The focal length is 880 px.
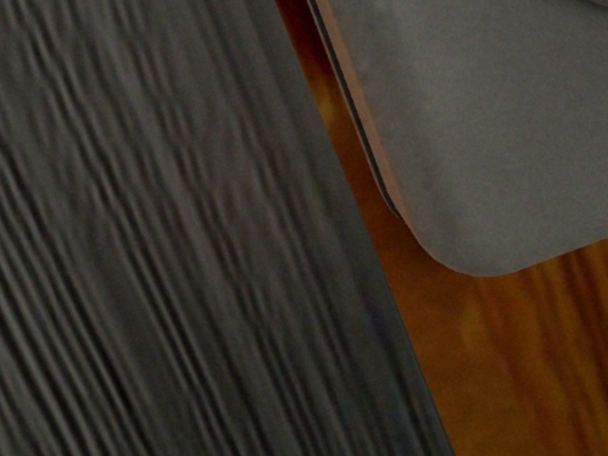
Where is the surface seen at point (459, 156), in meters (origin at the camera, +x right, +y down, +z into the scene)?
(0.110, -0.051, 0.628)

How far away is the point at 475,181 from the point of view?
633 mm

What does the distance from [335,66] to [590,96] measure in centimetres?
23.9

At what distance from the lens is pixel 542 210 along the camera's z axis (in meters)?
0.639

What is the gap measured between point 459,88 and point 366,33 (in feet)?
0.248

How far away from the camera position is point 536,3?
605 millimetres

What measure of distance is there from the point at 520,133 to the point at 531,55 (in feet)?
0.177

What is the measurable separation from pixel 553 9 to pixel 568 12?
0.010 meters

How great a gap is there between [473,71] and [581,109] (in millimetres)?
81

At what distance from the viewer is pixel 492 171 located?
0.631 meters

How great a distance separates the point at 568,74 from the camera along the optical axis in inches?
24.31

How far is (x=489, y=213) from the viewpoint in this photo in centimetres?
63.9

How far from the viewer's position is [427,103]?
0.618m

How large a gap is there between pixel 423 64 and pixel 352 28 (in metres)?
0.055

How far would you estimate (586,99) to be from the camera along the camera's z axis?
62.2 cm

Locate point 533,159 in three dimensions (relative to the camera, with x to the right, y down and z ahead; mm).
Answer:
(162, -49, 630)

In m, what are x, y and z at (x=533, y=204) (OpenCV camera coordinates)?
(0.164, -0.017, 0.638)

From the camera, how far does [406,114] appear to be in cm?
62.2
